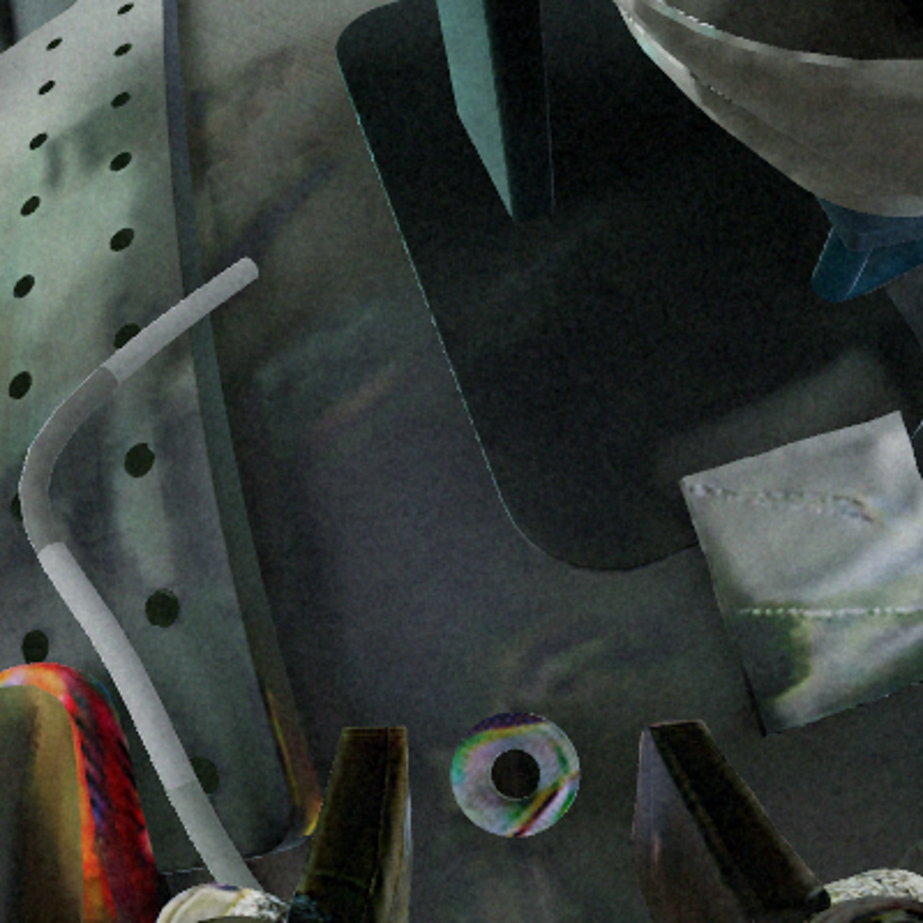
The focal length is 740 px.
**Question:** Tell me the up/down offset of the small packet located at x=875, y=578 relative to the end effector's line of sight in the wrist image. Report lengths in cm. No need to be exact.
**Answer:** 2 centimetres up

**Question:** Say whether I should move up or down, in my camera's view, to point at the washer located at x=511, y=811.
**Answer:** Down

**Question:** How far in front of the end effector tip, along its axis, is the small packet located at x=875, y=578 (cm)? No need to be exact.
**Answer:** 2 centimetres

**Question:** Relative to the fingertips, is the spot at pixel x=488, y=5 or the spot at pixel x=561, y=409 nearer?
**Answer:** The spot at pixel x=561, y=409

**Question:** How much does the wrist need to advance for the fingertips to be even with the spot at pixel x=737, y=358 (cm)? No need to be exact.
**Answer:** 4 centimetres

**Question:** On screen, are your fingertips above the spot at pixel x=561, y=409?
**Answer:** No

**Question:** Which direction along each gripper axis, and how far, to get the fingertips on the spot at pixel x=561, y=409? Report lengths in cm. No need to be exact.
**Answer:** 1 centimetre right, 4 centimetres up, 4 centimetres forward

